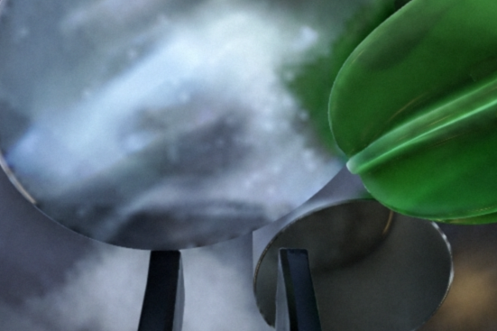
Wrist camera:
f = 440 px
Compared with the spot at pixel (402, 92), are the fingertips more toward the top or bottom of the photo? bottom
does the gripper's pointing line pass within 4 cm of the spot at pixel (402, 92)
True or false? false
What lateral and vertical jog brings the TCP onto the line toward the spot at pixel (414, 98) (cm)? right by 3.9 cm, up by 4.8 cm
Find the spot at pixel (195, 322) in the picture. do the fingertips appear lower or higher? higher
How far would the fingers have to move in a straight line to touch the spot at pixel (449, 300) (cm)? 8.3 cm
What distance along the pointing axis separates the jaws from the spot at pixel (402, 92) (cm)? 0.6 cm
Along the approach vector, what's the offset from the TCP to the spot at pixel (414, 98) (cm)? 0.5 cm
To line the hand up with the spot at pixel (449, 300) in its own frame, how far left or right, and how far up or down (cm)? right by 7.3 cm, down by 3.5 cm
